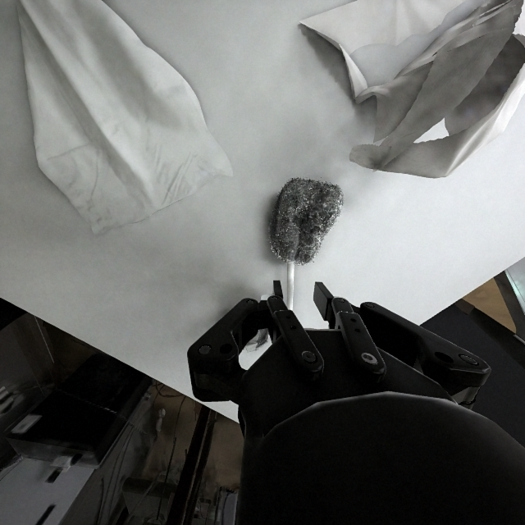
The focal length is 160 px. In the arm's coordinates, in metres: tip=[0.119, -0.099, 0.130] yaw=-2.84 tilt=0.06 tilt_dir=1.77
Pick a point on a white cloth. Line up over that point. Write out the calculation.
White cloth: pixel (81, 66)
Going straight down, the gripper lands at: (291, 273)
Error right in the picture ≈ -0.223 m
Error up in the picture ≈ 0.213 m
Picture right, in the arm's axes = (cos(yaw), sin(yaw)) = (cos(-2.84), sin(-2.84)) = (-0.955, -0.297)
Picture up, in the arm's axes = (-sin(yaw), cos(yaw)) = (0.297, -0.955)
Move = error right * picture right + error up * picture up = -0.223 * (-0.955, -0.297) + 0.213 * (0.297, -0.955) = (0.276, -0.137) m
New position = tip + move = (0.119, -0.099) + (0.276, -0.137) = (0.395, -0.236) m
Length of the move = sqrt(0.276^2 + (-0.137)^2) = 0.308 m
Lined up to begin with (within 0.02 m)? 0.308 >= 0.02, so no
